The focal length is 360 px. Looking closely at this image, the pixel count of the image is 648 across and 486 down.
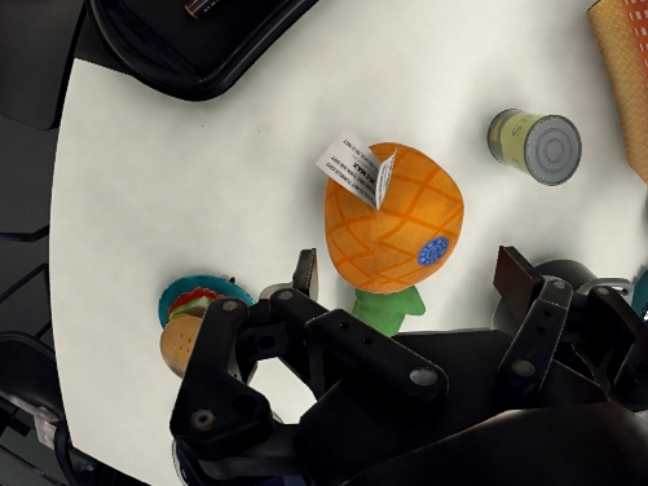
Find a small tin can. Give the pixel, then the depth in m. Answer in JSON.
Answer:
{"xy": [523, 136], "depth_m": 0.183}

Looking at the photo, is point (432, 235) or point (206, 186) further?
point (206, 186)

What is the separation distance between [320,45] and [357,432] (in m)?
0.231

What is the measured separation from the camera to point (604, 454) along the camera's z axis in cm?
3.0

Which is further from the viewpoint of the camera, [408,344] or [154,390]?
[154,390]

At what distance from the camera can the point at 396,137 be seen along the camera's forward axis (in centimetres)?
24.2

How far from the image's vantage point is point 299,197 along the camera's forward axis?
26.3 cm

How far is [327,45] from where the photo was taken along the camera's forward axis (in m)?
0.220

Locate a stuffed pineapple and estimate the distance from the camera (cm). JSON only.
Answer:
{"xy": [377, 228], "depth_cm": 17.7}

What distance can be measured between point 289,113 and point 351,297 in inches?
6.08

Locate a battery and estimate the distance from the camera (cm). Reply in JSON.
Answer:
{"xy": [202, 0], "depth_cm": 19.5}

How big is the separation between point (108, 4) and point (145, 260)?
0.215m

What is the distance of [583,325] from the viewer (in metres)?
0.107

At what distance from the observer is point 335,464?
6.1 cm

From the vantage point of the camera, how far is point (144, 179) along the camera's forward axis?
0.262 metres

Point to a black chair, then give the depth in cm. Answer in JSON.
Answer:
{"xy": [0, 354], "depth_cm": 81.8}

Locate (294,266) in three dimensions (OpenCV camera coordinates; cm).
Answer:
(-2.4, 1.9, 28.6)

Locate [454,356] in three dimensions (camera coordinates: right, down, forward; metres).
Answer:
(0.035, 0.030, 0.089)

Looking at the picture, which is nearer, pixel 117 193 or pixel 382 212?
pixel 382 212

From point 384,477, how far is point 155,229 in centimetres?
28.3

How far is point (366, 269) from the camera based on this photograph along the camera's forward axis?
0.653ft
